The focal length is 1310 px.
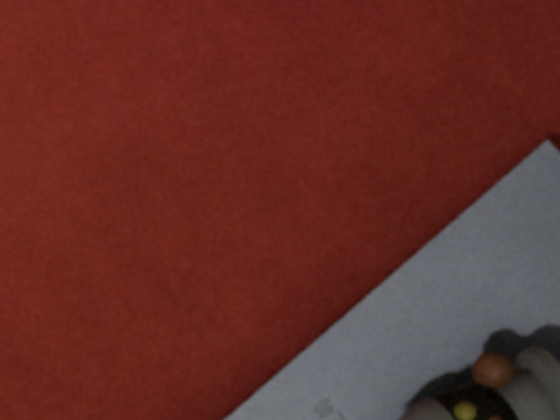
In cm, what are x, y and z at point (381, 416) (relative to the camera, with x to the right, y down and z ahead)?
(3.4, 7.0, 44.3)

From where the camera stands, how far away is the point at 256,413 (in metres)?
0.439

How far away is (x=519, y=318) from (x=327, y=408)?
0.246 feet

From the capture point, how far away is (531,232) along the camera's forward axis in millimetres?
470

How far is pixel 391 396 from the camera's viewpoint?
17.54 inches

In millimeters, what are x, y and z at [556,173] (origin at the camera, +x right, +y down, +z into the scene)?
(100, -13, 478)

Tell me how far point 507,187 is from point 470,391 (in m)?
0.088

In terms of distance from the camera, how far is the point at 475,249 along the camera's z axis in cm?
46.6

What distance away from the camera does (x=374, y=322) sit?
453 mm

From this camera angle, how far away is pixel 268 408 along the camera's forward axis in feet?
1.444

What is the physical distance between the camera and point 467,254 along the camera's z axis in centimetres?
46.5

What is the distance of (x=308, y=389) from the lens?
0.444 metres

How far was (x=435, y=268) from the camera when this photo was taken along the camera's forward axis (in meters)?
0.462

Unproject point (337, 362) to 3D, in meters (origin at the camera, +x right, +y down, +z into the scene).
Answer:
(0.020, 0.052, 0.448)

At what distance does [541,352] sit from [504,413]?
0.086 ft
